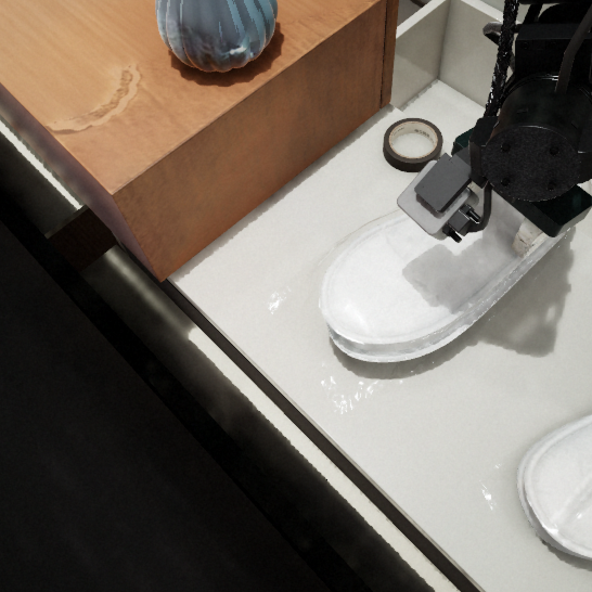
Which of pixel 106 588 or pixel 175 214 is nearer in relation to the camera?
pixel 175 214

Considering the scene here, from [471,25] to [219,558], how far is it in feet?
3.085

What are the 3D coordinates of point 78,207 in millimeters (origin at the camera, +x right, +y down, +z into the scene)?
(-239, -97, 675)

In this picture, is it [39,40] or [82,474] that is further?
[82,474]

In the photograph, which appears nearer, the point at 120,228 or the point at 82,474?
the point at 120,228

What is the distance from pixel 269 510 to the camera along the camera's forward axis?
50.9 centimetres

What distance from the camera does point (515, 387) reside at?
1.778 feet

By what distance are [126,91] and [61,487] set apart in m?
0.859

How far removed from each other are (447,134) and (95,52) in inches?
21.89

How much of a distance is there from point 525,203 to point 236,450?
313 millimetres

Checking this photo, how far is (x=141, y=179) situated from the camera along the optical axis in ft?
1.653

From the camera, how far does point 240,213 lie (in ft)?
2.093

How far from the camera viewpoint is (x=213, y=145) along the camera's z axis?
540mm

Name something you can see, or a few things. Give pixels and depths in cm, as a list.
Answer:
- black tape roll (402,164): 65.1 cm

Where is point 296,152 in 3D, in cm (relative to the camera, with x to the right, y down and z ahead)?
(0.0, -14.8, 63.8)

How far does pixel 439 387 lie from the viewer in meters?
0.547

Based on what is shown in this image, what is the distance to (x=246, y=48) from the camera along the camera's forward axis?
1.685 ft

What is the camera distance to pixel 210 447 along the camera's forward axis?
53.7 centimetres
